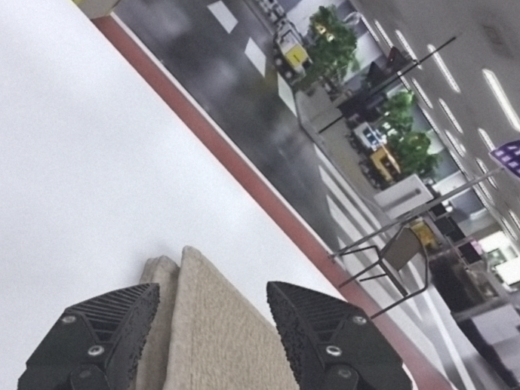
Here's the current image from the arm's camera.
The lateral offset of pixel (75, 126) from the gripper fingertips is 129 mm left.
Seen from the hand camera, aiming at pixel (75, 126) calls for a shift up.
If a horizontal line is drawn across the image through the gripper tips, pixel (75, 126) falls above it.
